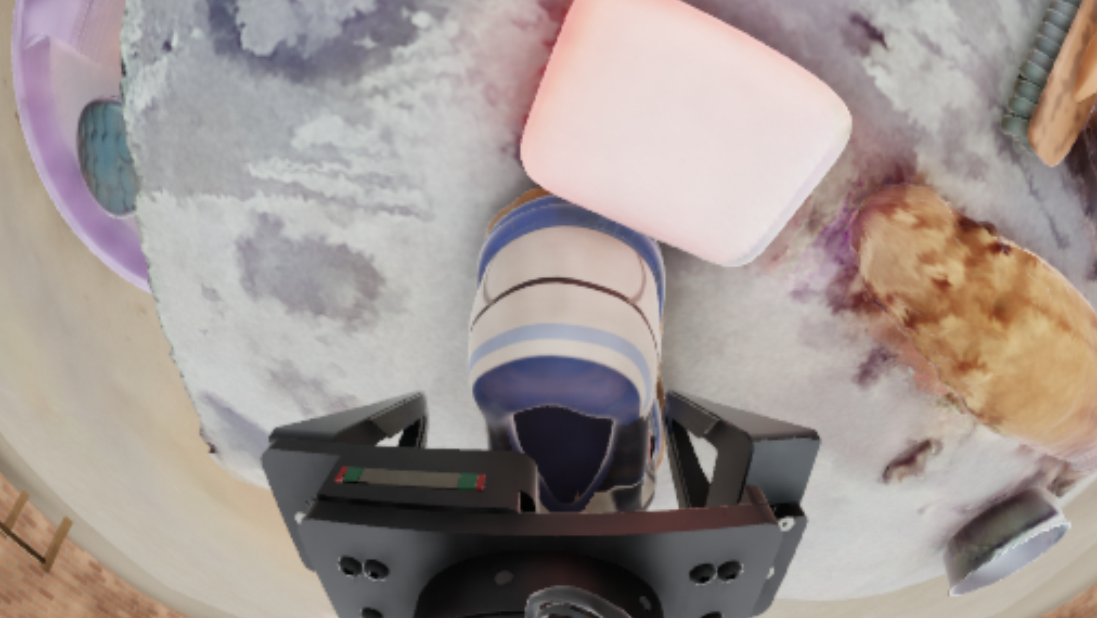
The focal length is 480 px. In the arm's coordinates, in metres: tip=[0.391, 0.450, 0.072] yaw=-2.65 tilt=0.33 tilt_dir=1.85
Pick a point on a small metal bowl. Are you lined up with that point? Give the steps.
Small metal bowl: at (978, 556)
Spot straight below the gripper: (551, 370)
Offset right in the image ≈ 0.367 m
Offset up in the image ≈ -0.172 m
Image right, in the arm's axes = (cos(yaw), sin(yaw)) = (cos(-2.65), sin(-2.65)) = (-0.882, -0.472)
Image up, in the arm's axes = (-sin(yaw), cos(yaw)) = (0.472, -0.882)
Move = offset right × image right + offset up × image up = 0.367 × (-0.882, -0.472) + (-0.172) × (0.472, -0.882) = (-0.405, -0.022) m
Goal = tip + move = (0.391, 0.450) + (-0.405, -0.022) = (-0.014, 0.428) m
Length of the move = √((-0.405)² + (-0.022)²) = 0.406 m
Lined up (within 0.02 m)? 0.406 ≥ 0.02, so no
